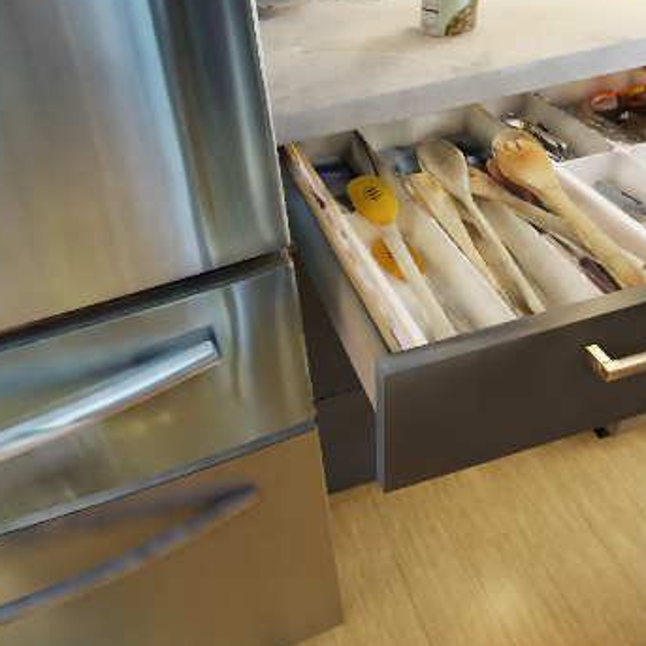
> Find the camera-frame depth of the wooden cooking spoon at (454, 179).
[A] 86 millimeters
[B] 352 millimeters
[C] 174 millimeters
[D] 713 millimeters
[D]
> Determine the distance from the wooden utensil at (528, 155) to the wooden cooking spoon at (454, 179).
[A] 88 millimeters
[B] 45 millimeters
[A]
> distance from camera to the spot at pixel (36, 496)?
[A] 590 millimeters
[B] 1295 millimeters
[A]
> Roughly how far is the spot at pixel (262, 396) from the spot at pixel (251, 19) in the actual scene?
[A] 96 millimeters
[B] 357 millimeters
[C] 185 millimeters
[B]
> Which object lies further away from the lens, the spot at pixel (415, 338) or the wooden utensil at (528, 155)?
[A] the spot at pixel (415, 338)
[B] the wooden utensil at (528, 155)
[B]
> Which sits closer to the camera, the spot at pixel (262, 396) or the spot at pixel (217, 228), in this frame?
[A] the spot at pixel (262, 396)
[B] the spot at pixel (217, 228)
[B]
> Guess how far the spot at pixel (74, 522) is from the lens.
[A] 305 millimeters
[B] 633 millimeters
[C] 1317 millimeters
[B]
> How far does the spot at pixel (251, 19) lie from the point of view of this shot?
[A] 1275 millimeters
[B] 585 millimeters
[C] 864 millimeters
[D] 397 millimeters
[D]
